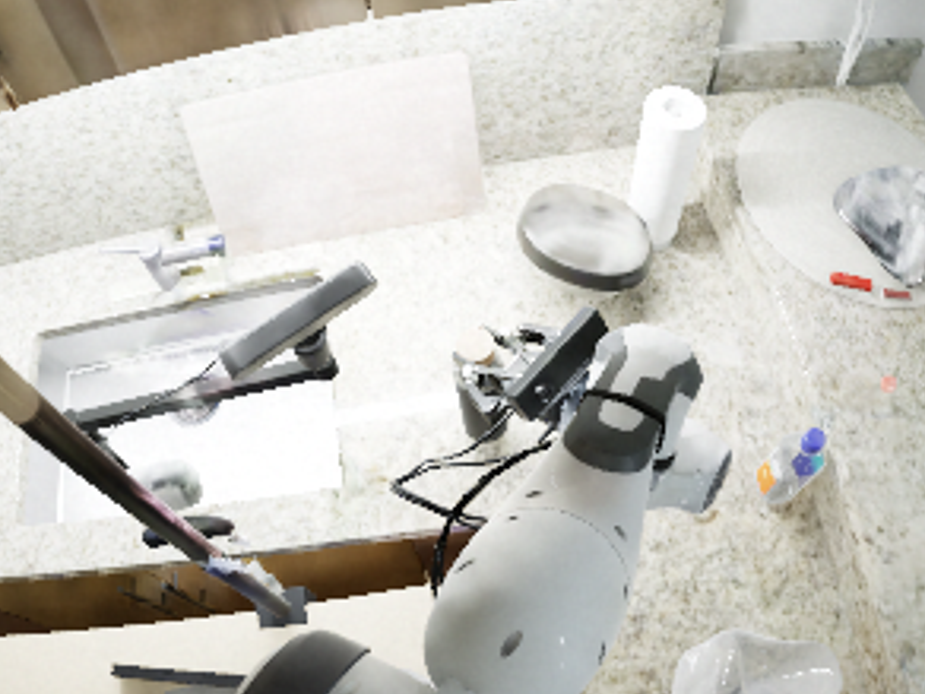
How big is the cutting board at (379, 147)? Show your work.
Physical size: about 45.9 cm
Edges: (203, 179), (477, 130)
Size in the image = sqrt((477 - 203)^2 + (179 - 130)^2) = 278 px
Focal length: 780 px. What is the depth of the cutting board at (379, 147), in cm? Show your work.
Distance = focal length * physical size / size in the image = 780 * 45.9 / 278 = 128.8 cm
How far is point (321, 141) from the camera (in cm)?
120.6
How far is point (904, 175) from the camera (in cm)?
108.8
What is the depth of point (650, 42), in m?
1.14
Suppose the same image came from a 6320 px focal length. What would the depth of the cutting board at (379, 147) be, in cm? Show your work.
Distance = focal length * physical size / size in the image = 6320 * 45.9 / 278 = 1043.5 cm
